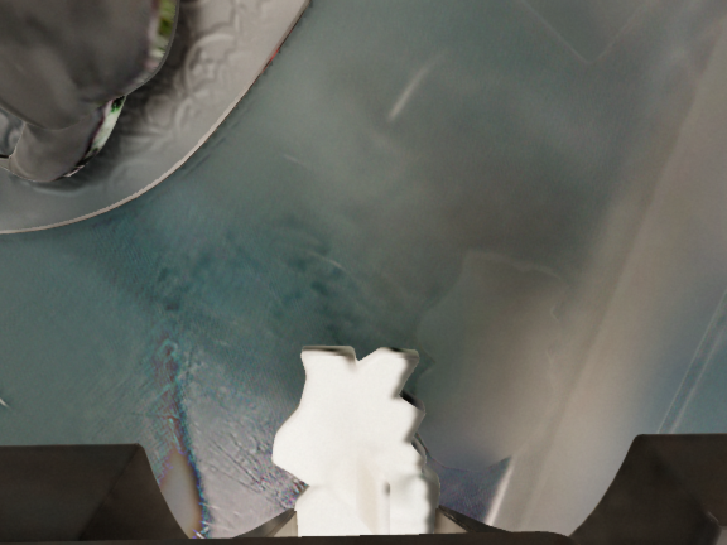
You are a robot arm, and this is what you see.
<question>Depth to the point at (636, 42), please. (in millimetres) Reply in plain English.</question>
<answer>Depth: 148 mm.</answer>
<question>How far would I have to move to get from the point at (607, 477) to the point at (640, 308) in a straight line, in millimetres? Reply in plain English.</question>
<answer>I get 76 mm.</answer>
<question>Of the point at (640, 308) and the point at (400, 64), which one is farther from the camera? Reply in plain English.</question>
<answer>The point at (640, 308) is more distant.</answer>
